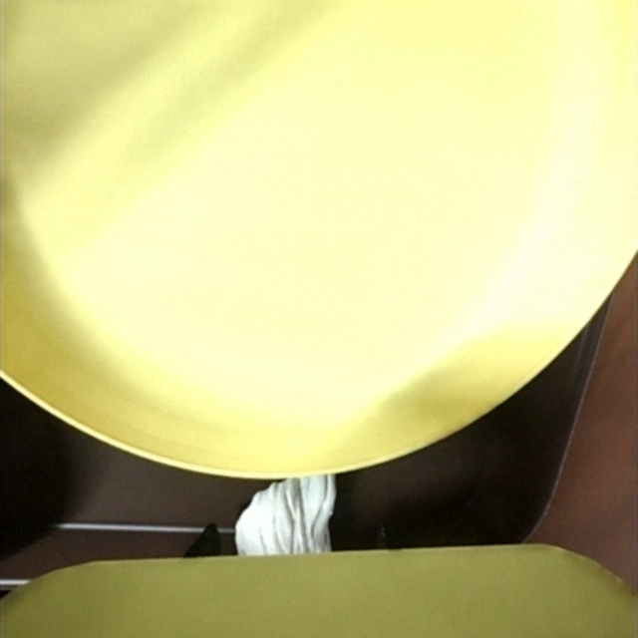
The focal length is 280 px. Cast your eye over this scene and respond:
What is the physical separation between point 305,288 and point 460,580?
78 mm

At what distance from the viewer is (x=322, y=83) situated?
75 millimetres

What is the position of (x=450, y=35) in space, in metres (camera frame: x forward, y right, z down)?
(0.072, 0.034, -0.073)

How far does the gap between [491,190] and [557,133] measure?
0.068 feet

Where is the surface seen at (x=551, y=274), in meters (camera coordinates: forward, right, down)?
(0.078, 0.065, -0.012)

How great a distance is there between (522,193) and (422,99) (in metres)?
0.039

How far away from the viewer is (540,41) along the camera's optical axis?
0.235ft

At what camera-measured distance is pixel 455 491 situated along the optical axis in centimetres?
11.2

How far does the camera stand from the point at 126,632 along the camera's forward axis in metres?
0.013

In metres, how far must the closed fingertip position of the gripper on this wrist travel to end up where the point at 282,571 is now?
0.109

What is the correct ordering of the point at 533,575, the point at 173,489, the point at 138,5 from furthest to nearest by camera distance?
the point at 173,489 → the point at 138,5 → the point at 533,575

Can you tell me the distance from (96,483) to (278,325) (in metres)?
0.100

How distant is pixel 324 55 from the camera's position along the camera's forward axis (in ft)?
0.240

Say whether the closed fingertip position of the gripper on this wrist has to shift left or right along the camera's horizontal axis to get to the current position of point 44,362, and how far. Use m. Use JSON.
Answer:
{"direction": "left", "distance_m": 0.071}

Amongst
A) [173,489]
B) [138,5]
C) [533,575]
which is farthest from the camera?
[173,489]

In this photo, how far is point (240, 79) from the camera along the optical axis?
0.075 m

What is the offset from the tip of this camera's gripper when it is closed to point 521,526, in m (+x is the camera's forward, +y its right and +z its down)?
(-0.003, 0.080, -0.008)

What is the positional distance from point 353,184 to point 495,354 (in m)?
0.065

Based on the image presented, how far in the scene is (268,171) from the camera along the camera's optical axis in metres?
0.080

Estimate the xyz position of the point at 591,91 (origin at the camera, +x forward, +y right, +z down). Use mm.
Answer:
(71, 69, -58)

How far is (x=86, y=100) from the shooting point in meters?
0.076

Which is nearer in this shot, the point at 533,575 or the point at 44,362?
the point at 533,575

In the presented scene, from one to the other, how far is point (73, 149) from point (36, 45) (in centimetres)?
2.4

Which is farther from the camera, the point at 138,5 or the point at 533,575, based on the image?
the point at 138,5

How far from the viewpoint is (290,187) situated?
0.266ft
